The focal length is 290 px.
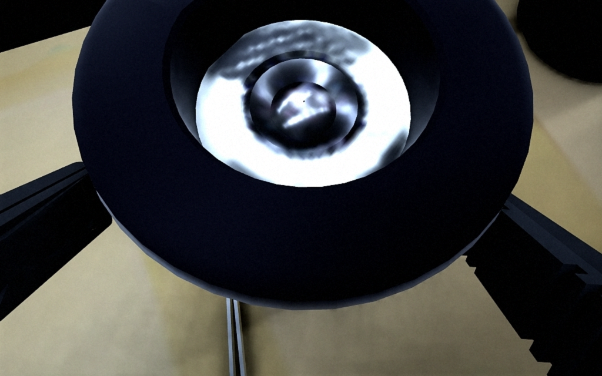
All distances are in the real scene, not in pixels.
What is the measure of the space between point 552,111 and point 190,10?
208 mm

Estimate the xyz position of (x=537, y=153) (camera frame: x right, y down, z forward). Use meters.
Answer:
(0.134, -0.020, 0.167)

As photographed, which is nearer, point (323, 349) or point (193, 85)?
point (193, 85)

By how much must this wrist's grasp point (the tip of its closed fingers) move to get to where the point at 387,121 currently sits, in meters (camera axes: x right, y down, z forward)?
(0.023, -0.020, 0.000)

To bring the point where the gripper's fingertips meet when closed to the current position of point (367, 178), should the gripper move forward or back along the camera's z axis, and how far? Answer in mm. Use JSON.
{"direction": "back", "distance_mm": 20}

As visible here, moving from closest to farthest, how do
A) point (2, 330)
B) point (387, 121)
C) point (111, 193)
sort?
point (111, 193)
point (387, 121)
point (2, 330)

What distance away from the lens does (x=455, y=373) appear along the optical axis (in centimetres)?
13.4

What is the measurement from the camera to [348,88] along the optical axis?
7.1 cm

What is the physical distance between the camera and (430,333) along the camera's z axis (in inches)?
5.45

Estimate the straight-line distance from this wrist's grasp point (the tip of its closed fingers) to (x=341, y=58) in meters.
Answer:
0.04

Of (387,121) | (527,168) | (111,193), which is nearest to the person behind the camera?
(111,193)

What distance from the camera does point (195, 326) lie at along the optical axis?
13.7cm

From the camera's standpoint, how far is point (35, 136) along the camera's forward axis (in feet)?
0.54

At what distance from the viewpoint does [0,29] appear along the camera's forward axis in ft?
0.58

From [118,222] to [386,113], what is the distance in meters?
0.06

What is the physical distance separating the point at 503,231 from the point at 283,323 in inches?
4.32

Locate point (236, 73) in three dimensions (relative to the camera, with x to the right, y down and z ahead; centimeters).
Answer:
(-1.6, -2.8, 7.2)

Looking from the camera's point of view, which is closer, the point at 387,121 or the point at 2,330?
the point at 387,121

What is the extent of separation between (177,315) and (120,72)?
0.394ft

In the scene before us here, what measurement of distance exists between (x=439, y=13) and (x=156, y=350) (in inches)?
6.35

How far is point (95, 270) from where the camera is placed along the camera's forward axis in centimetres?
14.3

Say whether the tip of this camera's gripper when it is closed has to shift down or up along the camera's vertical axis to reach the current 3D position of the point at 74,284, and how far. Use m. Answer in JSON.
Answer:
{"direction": "down", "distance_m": 0.042}

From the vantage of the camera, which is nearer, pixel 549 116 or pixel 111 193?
pixel 111 193

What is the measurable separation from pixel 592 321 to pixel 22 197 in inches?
3.45

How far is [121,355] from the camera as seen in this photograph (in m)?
0.13

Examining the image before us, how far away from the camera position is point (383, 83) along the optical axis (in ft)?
0.23

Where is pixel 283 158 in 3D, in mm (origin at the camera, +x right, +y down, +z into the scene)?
(-4, -7, 66)
